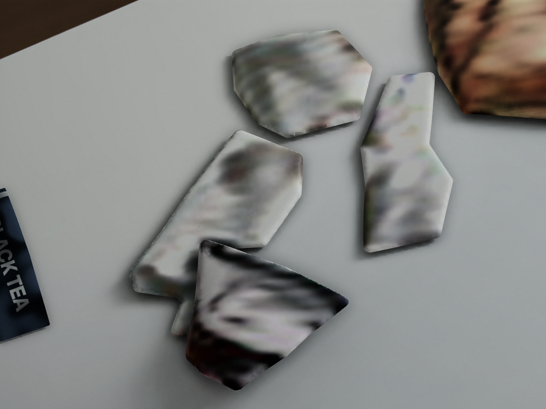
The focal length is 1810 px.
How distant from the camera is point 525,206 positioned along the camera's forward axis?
3.956 ft

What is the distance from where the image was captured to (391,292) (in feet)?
3.881

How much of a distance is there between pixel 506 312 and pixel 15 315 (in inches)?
12.69

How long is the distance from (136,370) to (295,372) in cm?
10.3

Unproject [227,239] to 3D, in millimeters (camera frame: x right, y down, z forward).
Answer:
(-30, 23, 1202)

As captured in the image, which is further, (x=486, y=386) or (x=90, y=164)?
(x=90, y=164)

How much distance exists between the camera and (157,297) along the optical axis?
3.913ft

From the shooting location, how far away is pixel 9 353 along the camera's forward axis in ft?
3.875

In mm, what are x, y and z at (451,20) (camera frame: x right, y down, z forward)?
(125, -129, 1261)

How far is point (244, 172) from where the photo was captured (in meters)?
1.222

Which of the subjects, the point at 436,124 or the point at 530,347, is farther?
the point at 436,124

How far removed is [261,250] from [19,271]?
0.162 m

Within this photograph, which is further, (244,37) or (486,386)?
(244,37)

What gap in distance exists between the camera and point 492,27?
1.252 meters

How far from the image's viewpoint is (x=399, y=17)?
1.282 meters

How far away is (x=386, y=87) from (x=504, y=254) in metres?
0.147

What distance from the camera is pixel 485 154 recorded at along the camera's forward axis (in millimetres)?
1226
